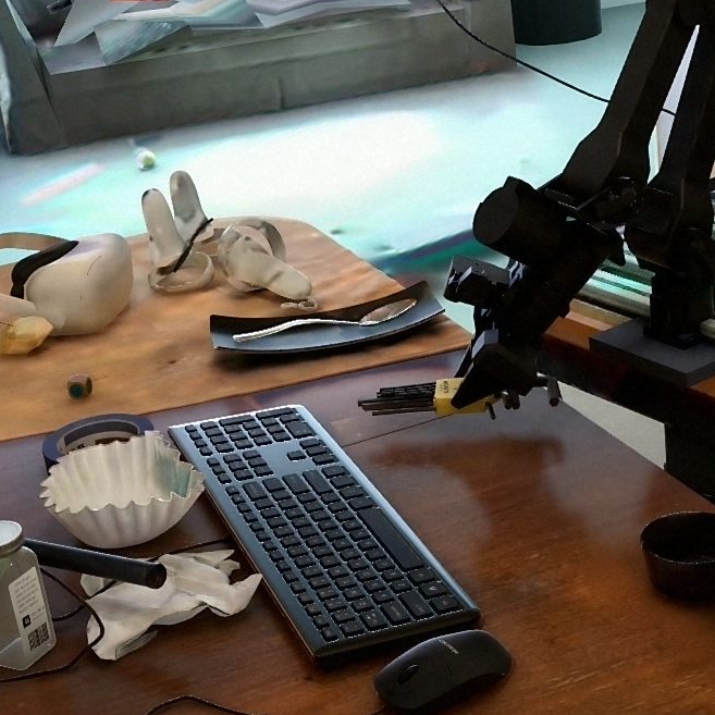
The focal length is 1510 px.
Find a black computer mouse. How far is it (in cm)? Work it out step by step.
Pixel: (470, 673)
Edges: (382, 702), (501, 643)
Apparent size = √((501 - 382)² + (702 - 643)²) = 133 px
Actual size ≈ 10.0 cm
Distance = focal length × actual size / apparent size = 1510 × 10.0 / 133 = 113.5 cm
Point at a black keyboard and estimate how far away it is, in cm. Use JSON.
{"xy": [301, 485], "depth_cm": 136.7}
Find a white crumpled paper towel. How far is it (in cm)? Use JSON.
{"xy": [186, 576], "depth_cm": 123.6}
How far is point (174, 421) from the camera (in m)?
1.568
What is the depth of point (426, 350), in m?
1.665
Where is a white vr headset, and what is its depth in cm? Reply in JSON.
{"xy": [101, 274], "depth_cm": 177.7}
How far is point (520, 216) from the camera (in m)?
1.344
